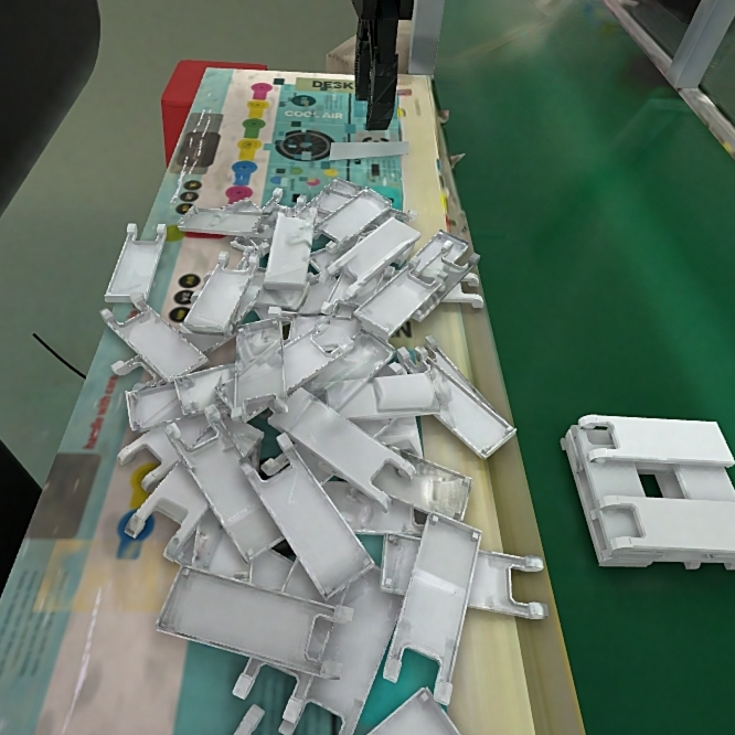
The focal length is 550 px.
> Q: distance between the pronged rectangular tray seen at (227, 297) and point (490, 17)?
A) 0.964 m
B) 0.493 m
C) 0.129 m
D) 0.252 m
A
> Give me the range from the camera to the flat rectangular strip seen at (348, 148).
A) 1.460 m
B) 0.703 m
B
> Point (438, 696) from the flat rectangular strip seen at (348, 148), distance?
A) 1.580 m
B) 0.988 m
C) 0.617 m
C
